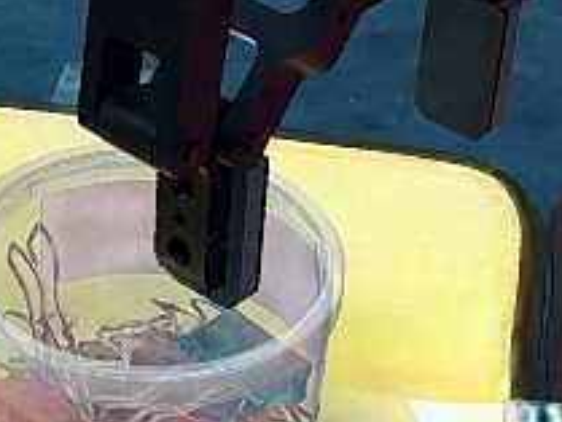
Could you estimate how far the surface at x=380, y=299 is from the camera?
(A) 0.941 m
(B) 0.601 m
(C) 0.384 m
(B) 0.601 m

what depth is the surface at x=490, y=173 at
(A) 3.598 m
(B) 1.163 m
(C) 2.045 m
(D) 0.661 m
(D) 0.661 m

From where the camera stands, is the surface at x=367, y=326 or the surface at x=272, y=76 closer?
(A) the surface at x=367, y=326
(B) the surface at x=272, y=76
(B) the surface at x=272, y=76

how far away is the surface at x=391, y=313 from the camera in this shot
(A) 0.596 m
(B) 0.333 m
(A) 0.596 m

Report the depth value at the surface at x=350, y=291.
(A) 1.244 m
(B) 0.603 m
(B) 0.603 m

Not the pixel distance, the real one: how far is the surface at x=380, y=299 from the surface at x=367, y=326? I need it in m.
0.014 m

